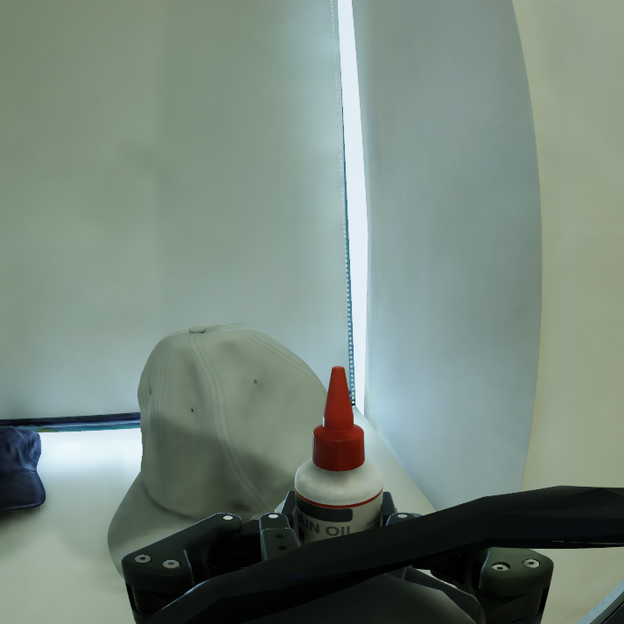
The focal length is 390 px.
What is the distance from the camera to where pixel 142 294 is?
56.0cm

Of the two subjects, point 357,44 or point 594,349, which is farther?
point 357,44

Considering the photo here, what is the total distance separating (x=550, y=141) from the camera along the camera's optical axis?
0.195m

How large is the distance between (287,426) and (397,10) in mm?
453

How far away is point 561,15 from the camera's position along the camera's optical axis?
18.5 cm

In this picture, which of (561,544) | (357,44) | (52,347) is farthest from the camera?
(52,347)

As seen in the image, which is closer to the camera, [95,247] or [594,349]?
[594,349]

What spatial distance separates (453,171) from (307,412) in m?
0.229

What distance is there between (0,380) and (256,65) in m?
0.678

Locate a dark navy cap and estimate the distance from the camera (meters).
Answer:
(0, 459), 0.392 meters

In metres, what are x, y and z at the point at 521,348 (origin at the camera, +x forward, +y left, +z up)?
(0.230, -0.137, -0.023)

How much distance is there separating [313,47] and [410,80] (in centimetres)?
29.6

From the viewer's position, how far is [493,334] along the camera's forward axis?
262mm

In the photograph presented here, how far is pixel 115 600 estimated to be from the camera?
0.250 metres

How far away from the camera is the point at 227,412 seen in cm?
25.9

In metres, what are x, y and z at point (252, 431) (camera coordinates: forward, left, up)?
(0.265, 0.043, -0.083)

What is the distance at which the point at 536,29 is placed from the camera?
0.183 metres

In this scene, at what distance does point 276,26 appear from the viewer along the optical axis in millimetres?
532
